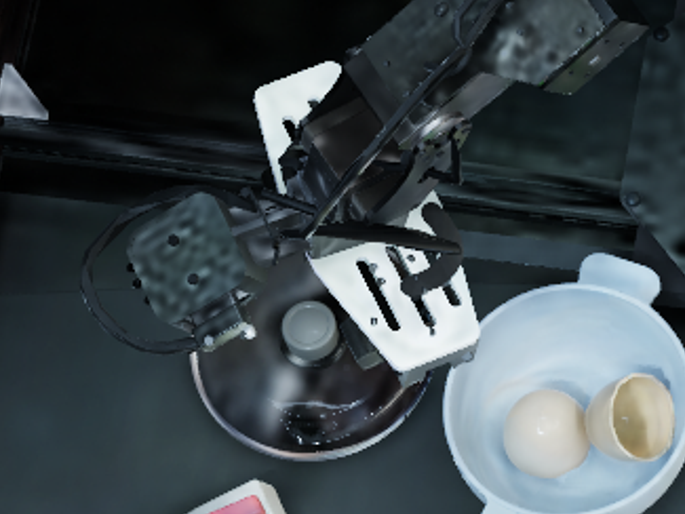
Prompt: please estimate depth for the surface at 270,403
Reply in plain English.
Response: 235 centimetres from the camera.

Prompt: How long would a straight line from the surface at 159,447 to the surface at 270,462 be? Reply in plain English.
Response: About 6 centimetres.

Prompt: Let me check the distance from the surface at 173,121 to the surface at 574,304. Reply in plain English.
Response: They're about 24 centimetres apart.

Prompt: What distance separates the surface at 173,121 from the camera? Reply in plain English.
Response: The camera is 244 centimetres from the surface at 173,121.

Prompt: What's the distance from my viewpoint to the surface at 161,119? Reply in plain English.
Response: Looks like 244 centimetres.

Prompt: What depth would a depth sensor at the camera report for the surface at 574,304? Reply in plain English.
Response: Around 232 centimetres.

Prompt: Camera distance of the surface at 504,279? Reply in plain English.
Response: Roughly 238 centimetres.

